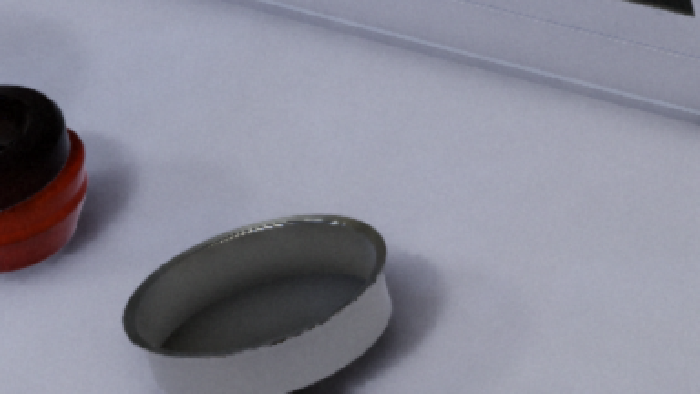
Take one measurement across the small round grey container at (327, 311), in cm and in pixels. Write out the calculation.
Real span ≈ 8.4 cm
Edges: (143, 350), (382, 270)
Span in pixels = √((382 - 143)² + (350 - 270)²) = 252 px
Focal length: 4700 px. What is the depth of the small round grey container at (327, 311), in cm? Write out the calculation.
Distance from the camera = focal length × real span / span in pixels = 4700 × 8.4 / 252 = 156.7 cm
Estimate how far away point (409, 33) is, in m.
1.742
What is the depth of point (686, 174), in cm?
162.8
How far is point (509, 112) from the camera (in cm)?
169.3
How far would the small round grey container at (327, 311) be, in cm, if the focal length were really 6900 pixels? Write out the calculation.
Distance from the camera = focal length × real span / span in pixels = 6900 × 8.4 / 252 = 230.0 cm
